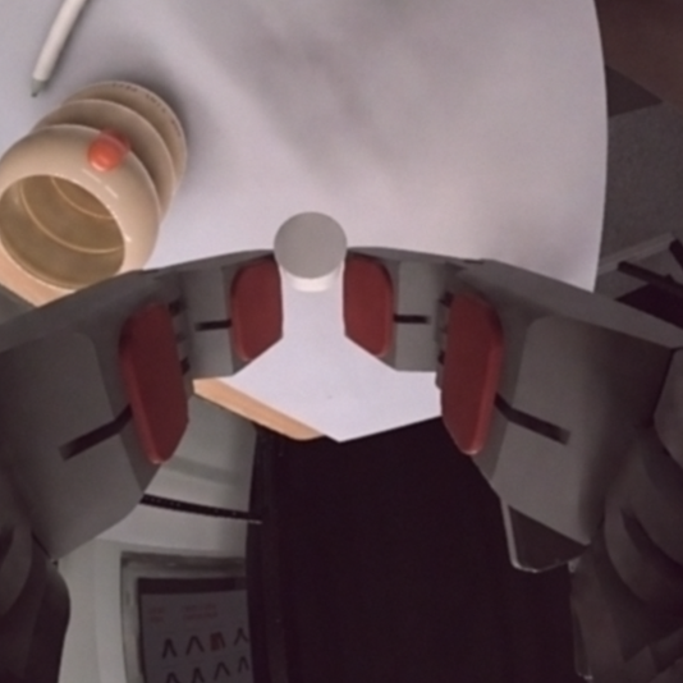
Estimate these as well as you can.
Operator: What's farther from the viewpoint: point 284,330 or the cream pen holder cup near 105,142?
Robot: point 284,330
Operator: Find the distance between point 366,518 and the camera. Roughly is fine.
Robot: 161 centimeters
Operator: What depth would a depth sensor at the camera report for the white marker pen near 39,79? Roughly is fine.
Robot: 12 centimeters
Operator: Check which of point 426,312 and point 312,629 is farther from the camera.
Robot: point 312,629
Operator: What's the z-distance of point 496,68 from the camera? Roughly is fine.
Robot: 17 centimeters
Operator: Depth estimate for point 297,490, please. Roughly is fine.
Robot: 182 centimeters
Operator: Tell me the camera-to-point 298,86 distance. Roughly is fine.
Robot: 18 centimeters
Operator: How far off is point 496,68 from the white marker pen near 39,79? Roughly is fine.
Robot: 28 centimeters
